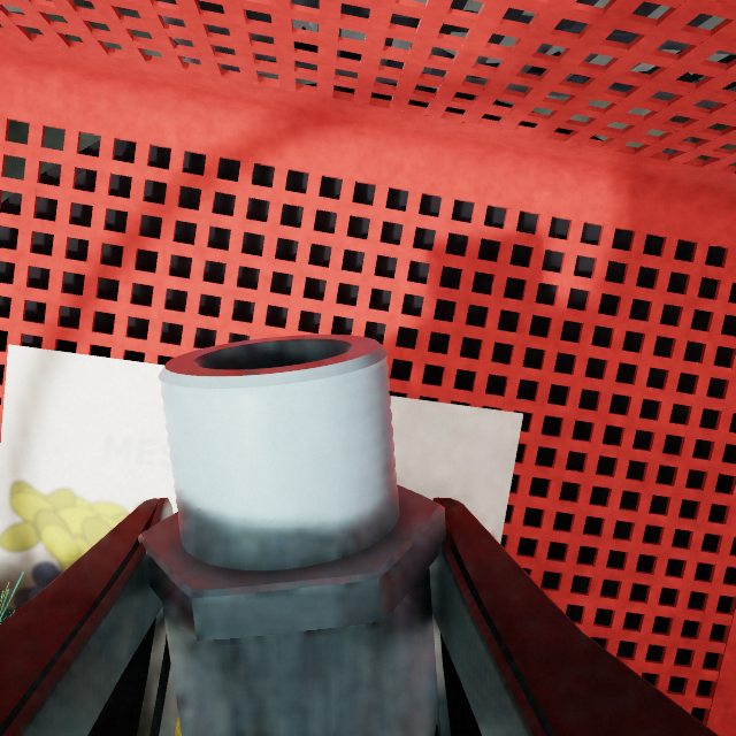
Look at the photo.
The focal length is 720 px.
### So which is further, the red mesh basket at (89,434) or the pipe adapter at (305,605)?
the red mesh basket

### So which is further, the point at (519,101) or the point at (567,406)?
the point at (567,406)

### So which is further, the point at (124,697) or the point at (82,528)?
the point at (82,528)

